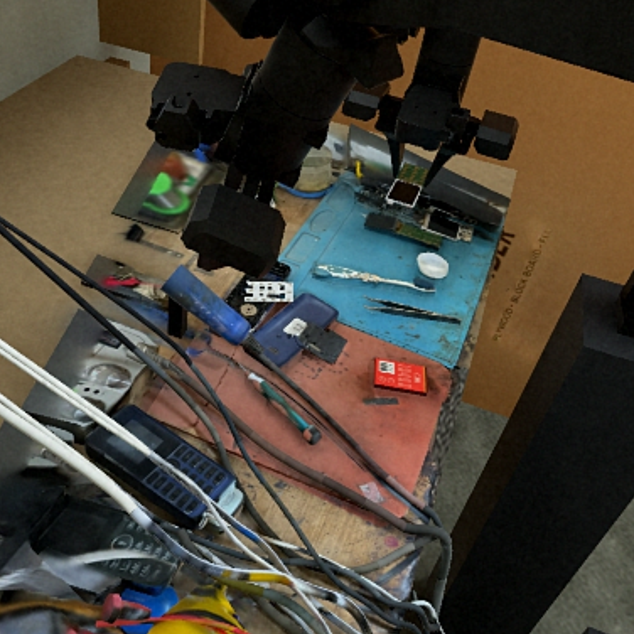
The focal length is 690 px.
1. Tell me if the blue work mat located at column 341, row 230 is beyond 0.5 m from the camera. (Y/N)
Y
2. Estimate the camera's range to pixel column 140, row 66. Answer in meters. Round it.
1.39
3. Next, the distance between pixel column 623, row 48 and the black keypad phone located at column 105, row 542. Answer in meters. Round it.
0.46
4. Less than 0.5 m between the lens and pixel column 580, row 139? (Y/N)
N
